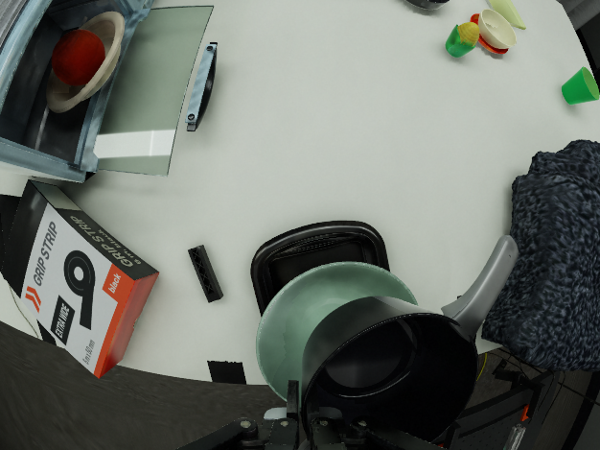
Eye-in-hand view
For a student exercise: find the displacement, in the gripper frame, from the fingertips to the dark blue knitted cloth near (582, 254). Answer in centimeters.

right by 34.1 centimetres, then up by 6.2 centimetres, then forward by 5.6 centimetres

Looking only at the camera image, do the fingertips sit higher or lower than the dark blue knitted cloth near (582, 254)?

lower

